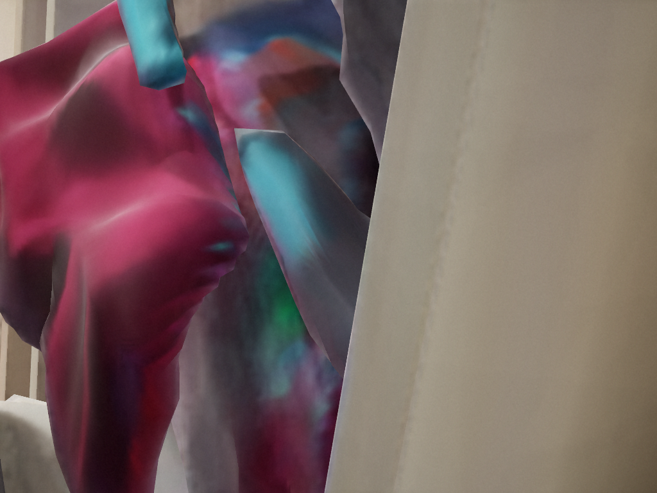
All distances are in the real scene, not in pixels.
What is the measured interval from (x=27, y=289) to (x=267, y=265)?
0.176ft

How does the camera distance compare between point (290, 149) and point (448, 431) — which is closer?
point (448, 431)

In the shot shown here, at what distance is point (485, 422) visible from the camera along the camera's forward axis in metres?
0.265

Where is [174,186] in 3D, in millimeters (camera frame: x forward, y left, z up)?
(410, 29, 11)

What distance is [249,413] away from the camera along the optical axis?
44.3cm

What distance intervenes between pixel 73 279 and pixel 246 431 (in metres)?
0.052

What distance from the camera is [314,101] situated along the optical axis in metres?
0.526

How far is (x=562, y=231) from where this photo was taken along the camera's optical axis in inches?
9.80

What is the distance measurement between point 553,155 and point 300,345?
0.203 m

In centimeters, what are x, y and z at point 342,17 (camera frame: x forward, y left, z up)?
(49.9, -0.3, 5.2)

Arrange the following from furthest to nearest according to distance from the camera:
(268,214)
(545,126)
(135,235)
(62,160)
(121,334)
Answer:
(62,160)
(268,214)
(135,235)
(121,334)
(545,126)

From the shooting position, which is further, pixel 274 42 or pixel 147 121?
pixel 274 42

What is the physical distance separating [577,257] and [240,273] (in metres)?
0.230

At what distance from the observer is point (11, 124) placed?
1.605 feet

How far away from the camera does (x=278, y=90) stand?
1.726 feet

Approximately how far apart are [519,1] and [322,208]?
0.639 ft

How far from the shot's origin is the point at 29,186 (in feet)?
1.510

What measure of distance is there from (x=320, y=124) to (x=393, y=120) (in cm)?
25.2

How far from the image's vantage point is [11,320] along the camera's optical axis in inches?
17.91

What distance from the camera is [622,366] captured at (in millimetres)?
266

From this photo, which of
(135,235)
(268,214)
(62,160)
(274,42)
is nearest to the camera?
(135,235)

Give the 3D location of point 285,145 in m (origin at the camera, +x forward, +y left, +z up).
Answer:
(0.436, 0.009, 0.020)

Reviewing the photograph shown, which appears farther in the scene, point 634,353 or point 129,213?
point 129,213
